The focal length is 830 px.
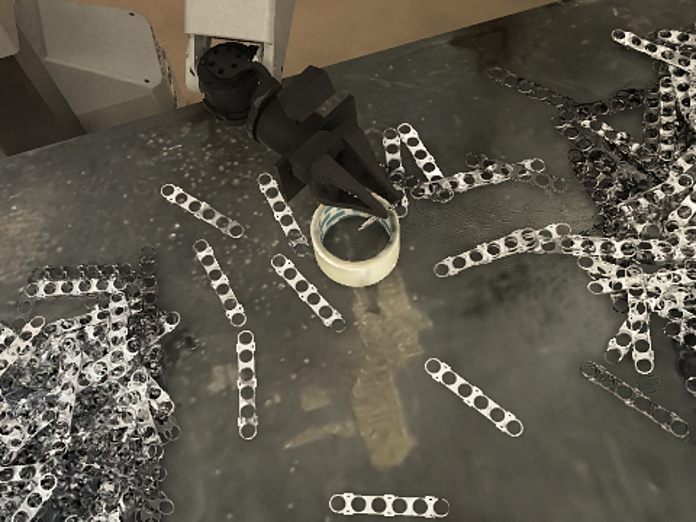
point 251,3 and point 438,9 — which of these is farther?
point 438,9

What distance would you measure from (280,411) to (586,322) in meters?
0.33

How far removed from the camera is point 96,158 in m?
0.98

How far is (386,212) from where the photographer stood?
751 mm

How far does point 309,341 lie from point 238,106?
25.5cm

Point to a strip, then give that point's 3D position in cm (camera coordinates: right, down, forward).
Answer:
(367, 508), at (1.9, 24.0, 80.7)

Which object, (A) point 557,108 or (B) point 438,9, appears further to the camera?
(B) point 438,9

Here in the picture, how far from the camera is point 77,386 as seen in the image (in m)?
0.83

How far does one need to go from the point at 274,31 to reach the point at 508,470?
0.48m

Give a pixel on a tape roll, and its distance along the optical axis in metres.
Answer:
(324, 219), 0.895 metres

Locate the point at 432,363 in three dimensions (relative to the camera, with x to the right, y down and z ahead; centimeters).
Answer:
(8.7, 10.6, 86.2)

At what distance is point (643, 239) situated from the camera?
0.90 metres

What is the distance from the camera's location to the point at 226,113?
833 millimetres

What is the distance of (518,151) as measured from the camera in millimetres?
954

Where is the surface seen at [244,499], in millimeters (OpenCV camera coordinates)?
(-103, 237, 818)

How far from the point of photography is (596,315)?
0.87 meters

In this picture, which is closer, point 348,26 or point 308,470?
point 308,470

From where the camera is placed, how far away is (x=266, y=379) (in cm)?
86.4

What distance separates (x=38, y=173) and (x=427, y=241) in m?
0.47
